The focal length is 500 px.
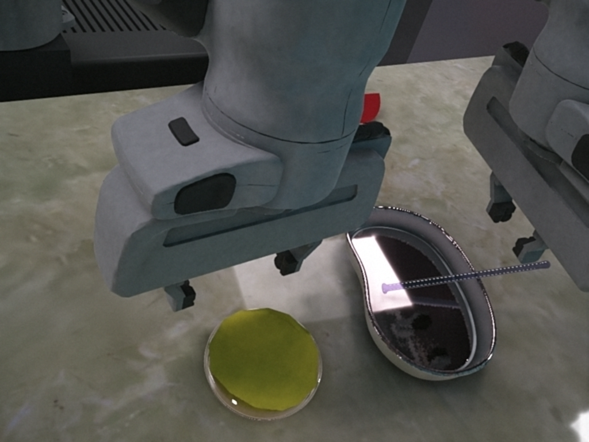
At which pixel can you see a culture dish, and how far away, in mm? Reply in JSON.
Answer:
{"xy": [252, 383], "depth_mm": 352}

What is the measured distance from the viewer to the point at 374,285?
0.469 metres

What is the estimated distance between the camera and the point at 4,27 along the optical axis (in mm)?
588

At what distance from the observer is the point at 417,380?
16.09 inches

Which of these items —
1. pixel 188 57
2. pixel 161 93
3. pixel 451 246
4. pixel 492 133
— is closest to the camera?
pixel 492 133

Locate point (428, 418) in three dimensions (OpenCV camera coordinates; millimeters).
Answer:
(103, 152, 386)

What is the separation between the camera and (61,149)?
50.3 cm

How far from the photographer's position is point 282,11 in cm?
20.5

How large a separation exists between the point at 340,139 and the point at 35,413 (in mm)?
258

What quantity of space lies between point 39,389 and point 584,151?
1.238ft

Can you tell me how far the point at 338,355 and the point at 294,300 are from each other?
6.1cm

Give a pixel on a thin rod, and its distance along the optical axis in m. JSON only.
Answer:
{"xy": [531, 266], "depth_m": 0.486}

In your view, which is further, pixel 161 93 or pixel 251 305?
pixel 161 93

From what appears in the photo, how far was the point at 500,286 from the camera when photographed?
1.688ft

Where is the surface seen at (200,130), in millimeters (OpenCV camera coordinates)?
(-48, -47, 258)

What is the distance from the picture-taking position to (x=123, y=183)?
0.888 feet

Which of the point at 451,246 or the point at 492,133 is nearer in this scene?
the point at 492,133

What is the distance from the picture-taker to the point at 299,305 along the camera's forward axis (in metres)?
0.434

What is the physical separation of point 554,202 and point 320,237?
0.552ft
